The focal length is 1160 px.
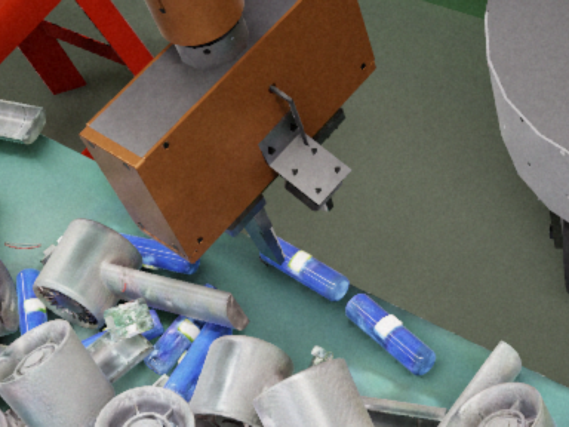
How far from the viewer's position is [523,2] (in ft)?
4.620

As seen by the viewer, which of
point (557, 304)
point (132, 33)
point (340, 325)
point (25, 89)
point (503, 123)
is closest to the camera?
point (340, 325)

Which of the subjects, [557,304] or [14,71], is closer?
[557,304]

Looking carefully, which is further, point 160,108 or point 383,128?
point 383,128

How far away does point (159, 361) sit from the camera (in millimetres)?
710

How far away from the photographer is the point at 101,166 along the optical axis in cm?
58.1

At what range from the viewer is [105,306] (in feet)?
2.398

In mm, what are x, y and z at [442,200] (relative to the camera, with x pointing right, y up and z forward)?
(229, 18, 1682)

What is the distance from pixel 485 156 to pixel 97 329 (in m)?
1.052

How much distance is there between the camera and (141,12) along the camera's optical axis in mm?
2111

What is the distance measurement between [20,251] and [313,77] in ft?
0.989

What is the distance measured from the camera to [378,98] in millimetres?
1833

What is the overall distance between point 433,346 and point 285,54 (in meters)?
0.205

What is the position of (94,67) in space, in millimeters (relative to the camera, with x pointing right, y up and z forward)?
(-336, 258, 2057)

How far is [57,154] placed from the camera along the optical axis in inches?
33.93

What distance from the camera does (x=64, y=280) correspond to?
720 millimetres

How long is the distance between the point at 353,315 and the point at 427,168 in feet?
3.457

